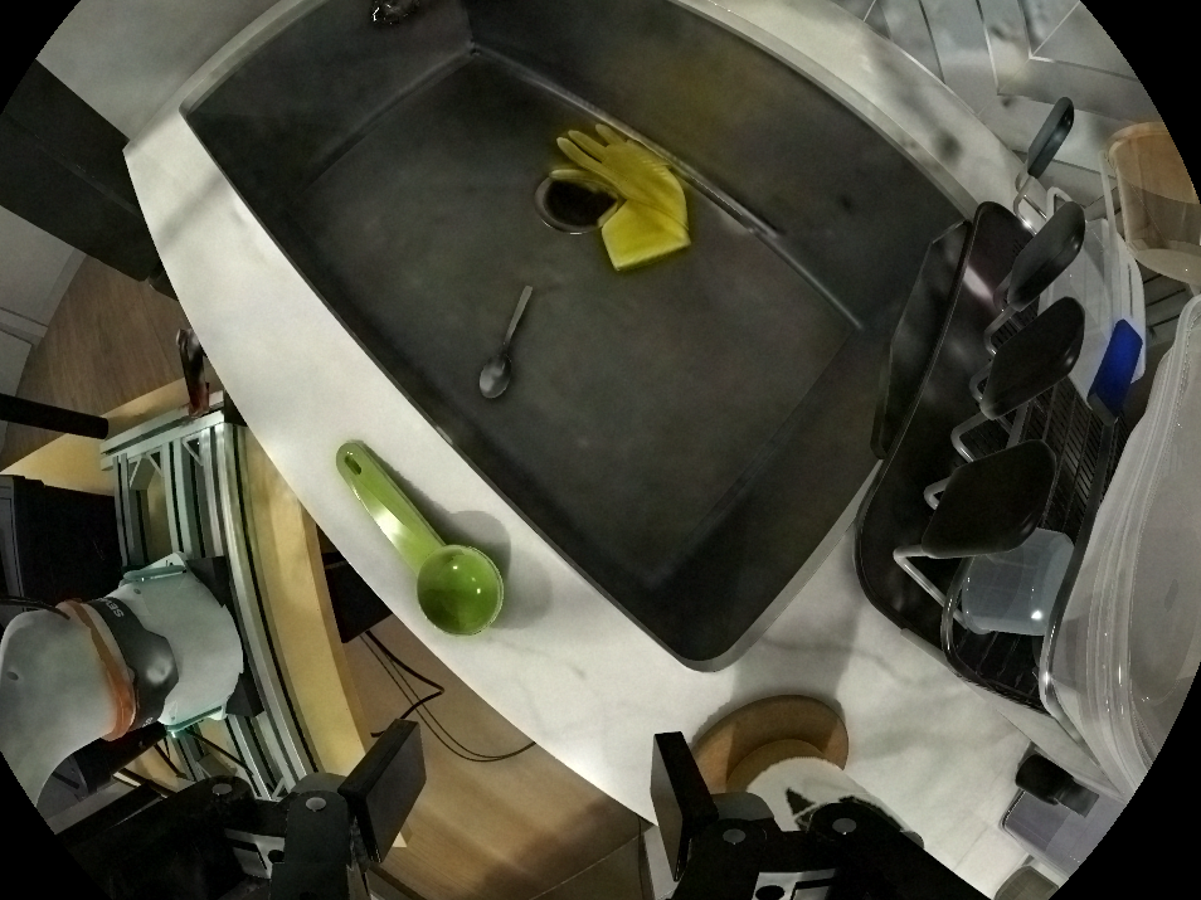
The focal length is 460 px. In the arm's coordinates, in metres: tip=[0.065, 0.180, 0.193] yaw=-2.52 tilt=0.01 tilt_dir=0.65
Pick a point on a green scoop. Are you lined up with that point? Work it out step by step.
Green scoop: pixel (452, 599)
Where the gripper would land: (559, 639)
Offset right in the picture ≈ -0.052 m
Offset up in the picture ≈ 0.019 m
Picture right, in the arm's axes = (cos(yaw), sin(yaw)) = (cos(-2.52), sin(-2.52)) = (-0.813, -0.582)
Picture up, in the arm's axes = (-sin(yaw), cos(yaw)) = (0.582, -0.813)
Move = offset right · picture right + offset up · picture up = -0.052 · (-0.813, -0.582) + 0.019 · (0.582, -0.813) = (0.053, 0.015) m
Target = tip + move = (0.065, 0.180) + (0.053, 0.015) = (0.118, 0.195) m
Distance to move = √(0.053² + 0.015²) = 0.055 m
Lined up (within 0.02 m)? 0.055 ≥ 0.02, so no
